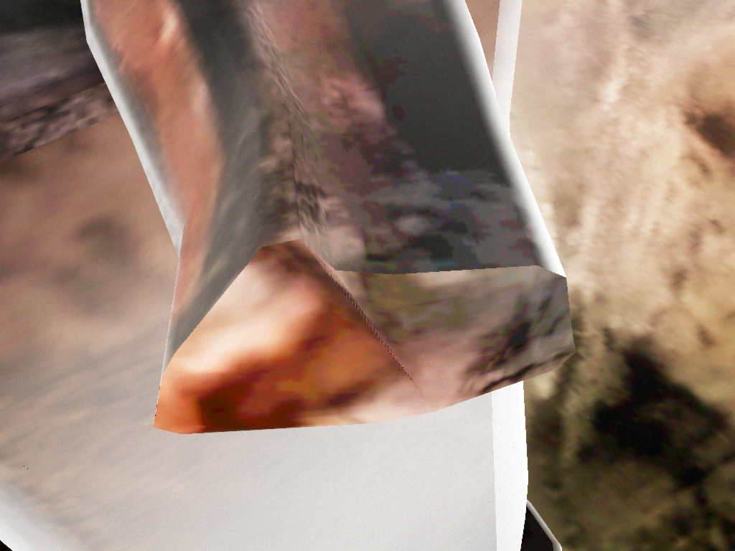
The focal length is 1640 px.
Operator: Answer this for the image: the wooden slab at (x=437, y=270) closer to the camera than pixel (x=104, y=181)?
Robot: yes
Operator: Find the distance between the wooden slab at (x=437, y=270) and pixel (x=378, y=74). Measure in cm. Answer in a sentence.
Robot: The wooden slab at (x=437, y=270) and pixel (x=378, y=74) sit about 5.9 centimeters from each other.
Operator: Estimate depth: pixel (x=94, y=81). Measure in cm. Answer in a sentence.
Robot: The distance from the camera to pixel (x=94, y=81) is 46.5 centimeters.
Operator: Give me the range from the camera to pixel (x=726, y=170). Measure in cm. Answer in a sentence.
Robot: Pixel (x=726, y=170) appears at a camera distance of 175.4 centimeters.
